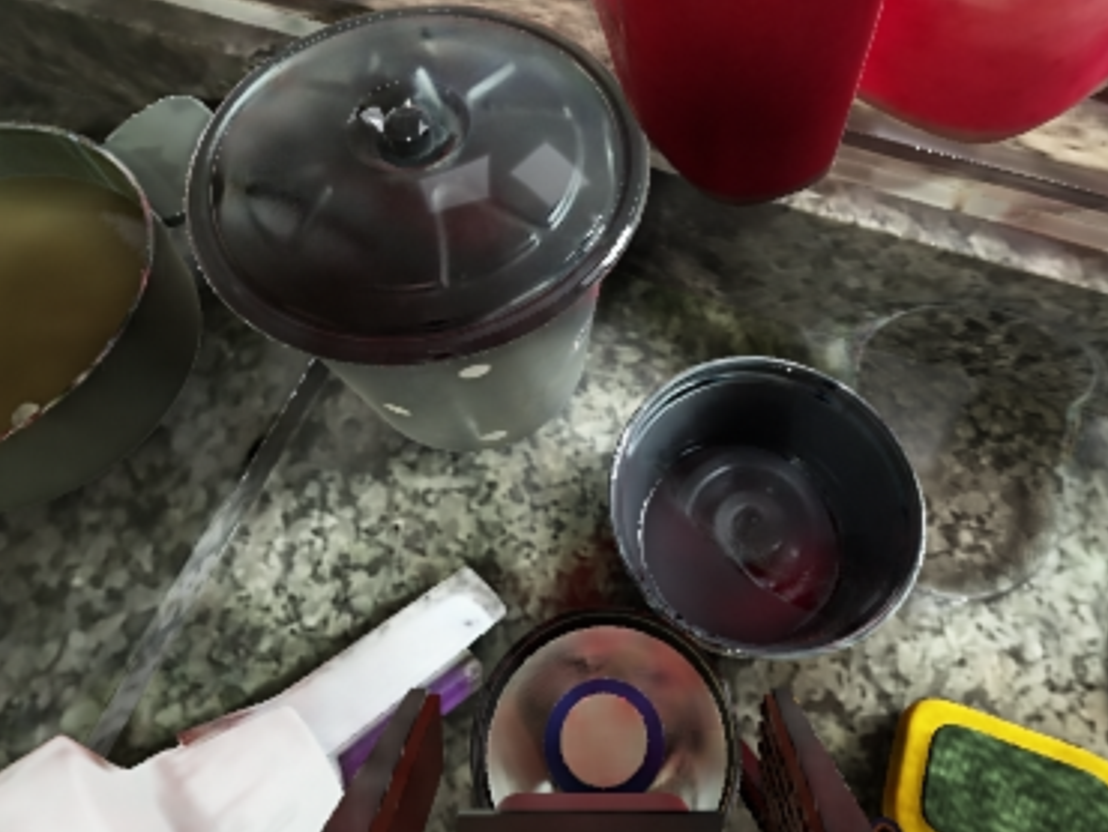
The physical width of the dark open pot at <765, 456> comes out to 13.8 cm.
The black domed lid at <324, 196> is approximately 18.5 cm in width.
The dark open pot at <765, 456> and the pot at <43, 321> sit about 37.7 cm from each other.
